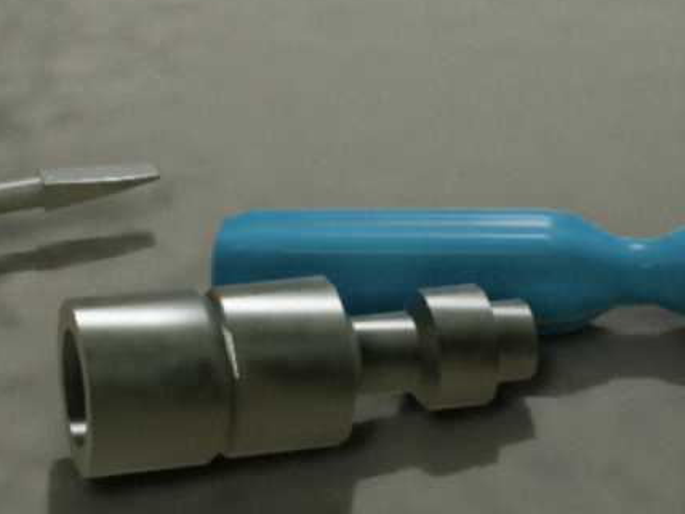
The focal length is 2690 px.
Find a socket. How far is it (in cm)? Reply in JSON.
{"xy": [269, 393], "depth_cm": 38.1}
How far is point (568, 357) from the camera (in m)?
0.412
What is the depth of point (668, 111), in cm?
48.3
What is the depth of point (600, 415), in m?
0.397
